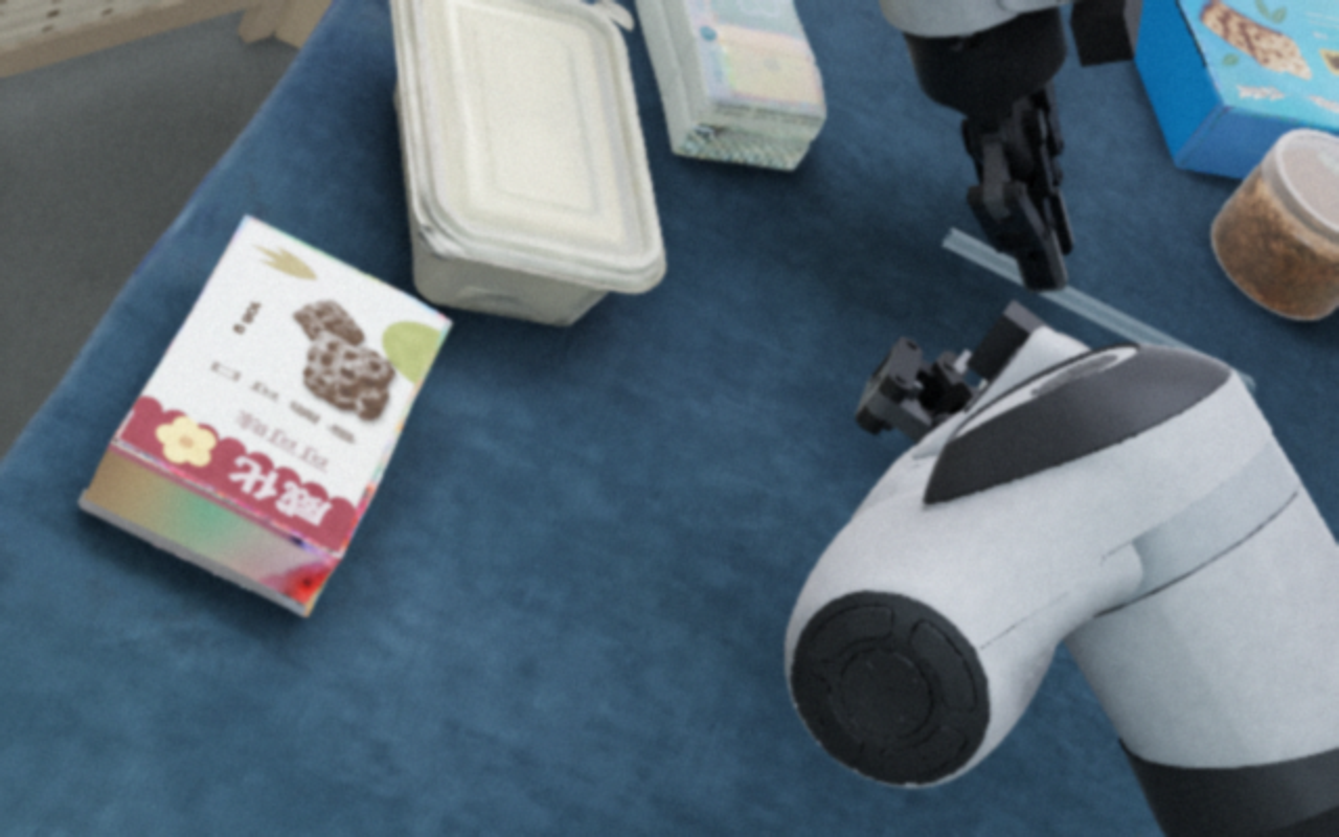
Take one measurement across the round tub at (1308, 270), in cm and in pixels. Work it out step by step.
Physical size ~ 8.2 cm
Edge pixels: (1230, 198), (1324, 316)
Size in pixels = sqrt((1324 - 1230)**2 + (316 - 198)**2) = 151 px
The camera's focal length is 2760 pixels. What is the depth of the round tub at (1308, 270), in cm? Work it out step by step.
Depth = focal length * physical size / size in pixels = 2760 * 8.2 / 151 = 149.9 cm
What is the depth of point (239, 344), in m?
1.112
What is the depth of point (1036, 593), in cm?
88.9
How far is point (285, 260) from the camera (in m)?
1.153
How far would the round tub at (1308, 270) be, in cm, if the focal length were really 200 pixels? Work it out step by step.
Depth = focal length * physical size / size in pixels = 200 * 8.2 / 151 = 10.9 cm
